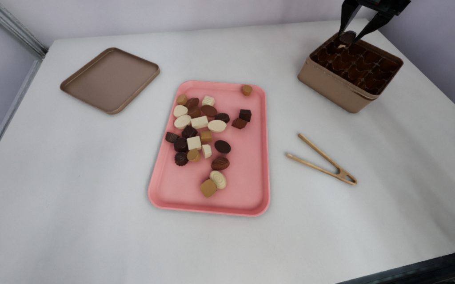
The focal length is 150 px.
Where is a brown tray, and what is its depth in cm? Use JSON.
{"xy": [108, 76], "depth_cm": 40.3}
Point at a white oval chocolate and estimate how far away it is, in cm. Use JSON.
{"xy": [220, 124], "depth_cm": 33.1}
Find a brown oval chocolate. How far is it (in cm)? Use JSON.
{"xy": [215, 165], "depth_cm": 28.5}
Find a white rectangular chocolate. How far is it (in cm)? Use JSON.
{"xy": [199, 124], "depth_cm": 32.5}
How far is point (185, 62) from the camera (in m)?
0.438
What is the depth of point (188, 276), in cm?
23.0
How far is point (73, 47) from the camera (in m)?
0.453
